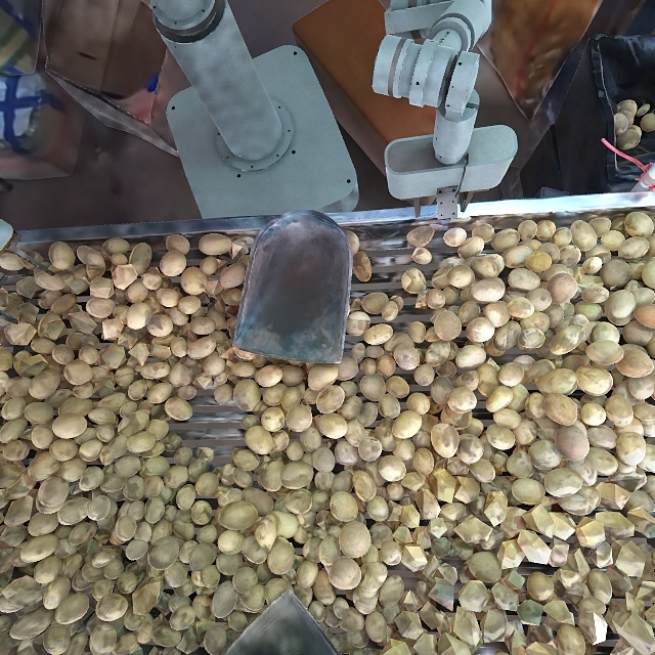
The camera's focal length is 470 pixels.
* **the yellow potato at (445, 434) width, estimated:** 4.4 cm
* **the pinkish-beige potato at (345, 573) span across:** 4.9 cm
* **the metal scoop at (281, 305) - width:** 18.0 cm
